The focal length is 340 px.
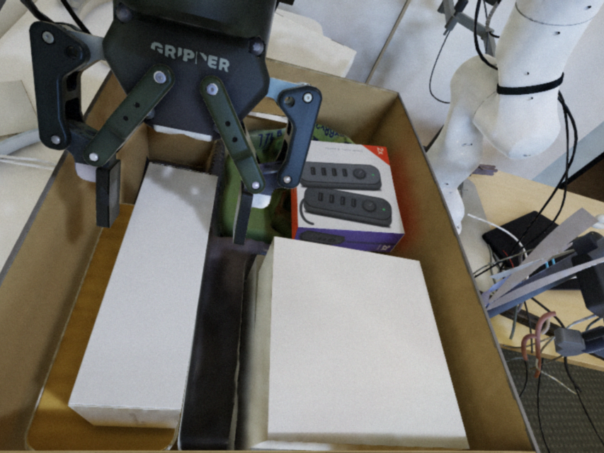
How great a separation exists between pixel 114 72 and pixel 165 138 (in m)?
0.322

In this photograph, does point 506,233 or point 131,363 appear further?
point 506,233

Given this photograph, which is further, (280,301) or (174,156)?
(174,156)

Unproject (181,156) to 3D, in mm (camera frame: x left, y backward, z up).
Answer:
(179, -494, 105)

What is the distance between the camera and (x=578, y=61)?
4.968 feet

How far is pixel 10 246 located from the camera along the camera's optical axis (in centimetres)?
42.4

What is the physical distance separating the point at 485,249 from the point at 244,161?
0.988 meters

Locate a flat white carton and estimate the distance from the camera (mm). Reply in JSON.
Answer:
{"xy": [321, 371], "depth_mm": 231}

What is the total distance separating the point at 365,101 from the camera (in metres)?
0.440

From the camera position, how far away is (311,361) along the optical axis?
9.16 inches

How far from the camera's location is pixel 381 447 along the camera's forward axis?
8.98 inches

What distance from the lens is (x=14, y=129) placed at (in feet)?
1.725

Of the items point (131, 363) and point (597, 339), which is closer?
point (131, 363)

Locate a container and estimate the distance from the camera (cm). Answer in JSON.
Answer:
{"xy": [25, 435], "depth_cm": 20.4}

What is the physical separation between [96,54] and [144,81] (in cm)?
2.9

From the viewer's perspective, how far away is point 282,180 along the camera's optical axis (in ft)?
0.661

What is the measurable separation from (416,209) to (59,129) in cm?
31.6

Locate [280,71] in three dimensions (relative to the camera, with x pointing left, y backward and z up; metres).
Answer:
(0.026, -0.401, 0.184)

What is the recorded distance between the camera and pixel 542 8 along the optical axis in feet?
1.707
